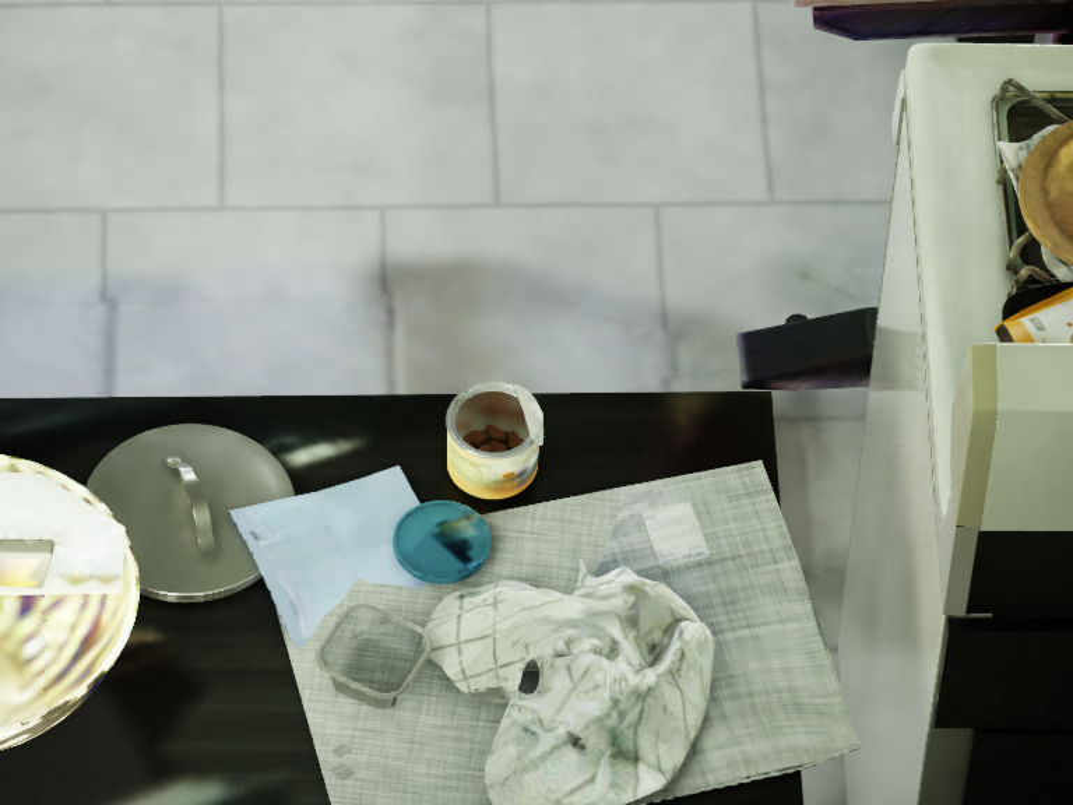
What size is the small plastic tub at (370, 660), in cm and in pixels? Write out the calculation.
Real size: about 8.8 cm
Opposite edges: (332, 626), (413, 680)
Size in the image = sqrt((413 - 332)^2 + (680 - 626)^2) = 97 px
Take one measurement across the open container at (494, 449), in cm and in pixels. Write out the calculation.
Real size: about 10.5 cm
Opposite edges: (494, 381), (494, 499)
Size in the image = 499 - 381 = 118 px
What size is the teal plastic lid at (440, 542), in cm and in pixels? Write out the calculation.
Real size: about 8.7 cm
Opposite edges: (392, 542), (491, 542)
Size in the image = 491 - 392 = 99 px
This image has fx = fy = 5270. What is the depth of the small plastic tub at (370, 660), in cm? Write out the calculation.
Distance from the camera = focal length * real size / size in the image = 5270 * 8.8 / 97 = 478.1 cm
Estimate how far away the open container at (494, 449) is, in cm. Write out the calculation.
Distance from the camera = focal length * real size / size in the image = 5270 * 10.5 / 118 = 468.9 cm
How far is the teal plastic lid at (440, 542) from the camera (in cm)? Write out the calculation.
Distance from the camera = focal length * real size / size in the image = 5270 * 8.7 / 99 = 463.1 cm
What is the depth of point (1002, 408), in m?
4.249
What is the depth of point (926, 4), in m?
5.161
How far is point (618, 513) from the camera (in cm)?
468.7
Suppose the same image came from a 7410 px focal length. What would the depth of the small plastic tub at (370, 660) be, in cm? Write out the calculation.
Distance from the camera = focal length * real size / size in the image = 7410 * 8.8 / 97 = 672.2 cm
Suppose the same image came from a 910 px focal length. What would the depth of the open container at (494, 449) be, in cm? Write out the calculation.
Distance from the camera = focal length * real size / size in the image = 910 * 10.5 / 118 = 81.0 cm
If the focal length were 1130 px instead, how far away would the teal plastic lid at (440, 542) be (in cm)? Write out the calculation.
Distance from the camera = focal length * real size / size in the image = 1130 * 8.7 / 99 = 99.3 cm
